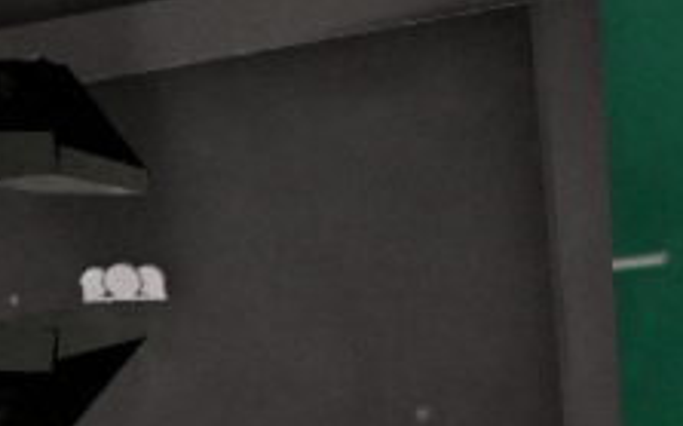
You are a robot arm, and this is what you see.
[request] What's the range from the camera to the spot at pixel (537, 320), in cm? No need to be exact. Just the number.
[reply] 20
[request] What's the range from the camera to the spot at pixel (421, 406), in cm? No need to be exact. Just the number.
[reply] 21
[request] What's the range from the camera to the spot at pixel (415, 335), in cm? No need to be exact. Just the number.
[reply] 20
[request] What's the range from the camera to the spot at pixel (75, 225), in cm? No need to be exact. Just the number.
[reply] 19
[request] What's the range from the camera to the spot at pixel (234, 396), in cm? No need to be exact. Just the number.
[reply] 21
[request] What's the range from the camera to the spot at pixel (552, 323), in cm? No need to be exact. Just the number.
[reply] 20
